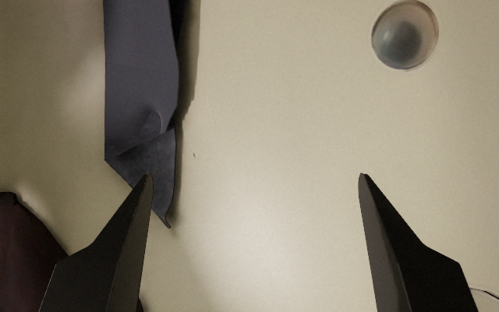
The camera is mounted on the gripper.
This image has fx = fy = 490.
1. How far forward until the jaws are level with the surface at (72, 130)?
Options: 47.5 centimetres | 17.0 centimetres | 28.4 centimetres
17.0 centimetres
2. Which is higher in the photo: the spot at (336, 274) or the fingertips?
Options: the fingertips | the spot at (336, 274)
the fingertips
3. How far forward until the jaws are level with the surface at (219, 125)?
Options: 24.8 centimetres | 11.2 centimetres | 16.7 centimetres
11.2 centimetres
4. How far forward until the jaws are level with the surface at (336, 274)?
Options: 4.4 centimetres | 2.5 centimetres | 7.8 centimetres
4.4 centimetres
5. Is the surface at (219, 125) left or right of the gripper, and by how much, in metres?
left 0.017 metres
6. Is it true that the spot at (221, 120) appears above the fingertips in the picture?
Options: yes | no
yes
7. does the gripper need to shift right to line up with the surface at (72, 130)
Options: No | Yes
No
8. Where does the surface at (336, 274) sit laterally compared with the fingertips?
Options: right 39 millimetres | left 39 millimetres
right 39 millimetres
